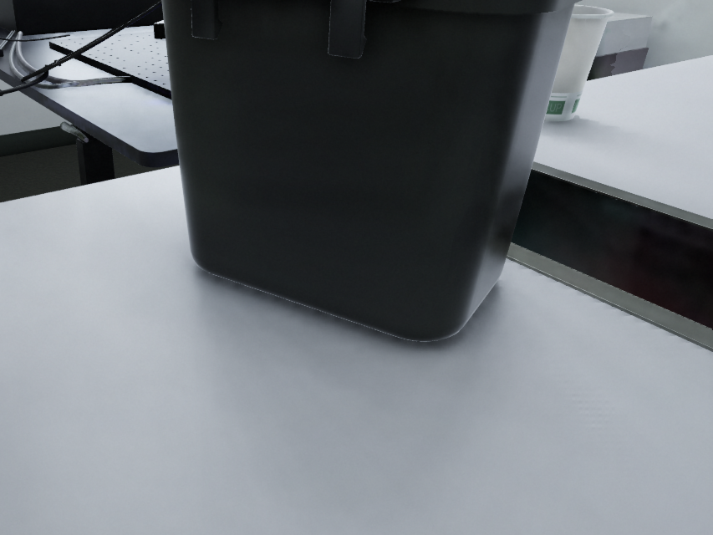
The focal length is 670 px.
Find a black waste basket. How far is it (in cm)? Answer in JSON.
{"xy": [331, 185], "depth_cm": 30.2}
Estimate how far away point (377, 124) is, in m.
0.277
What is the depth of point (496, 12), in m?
0.238
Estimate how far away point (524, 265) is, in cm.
39.3
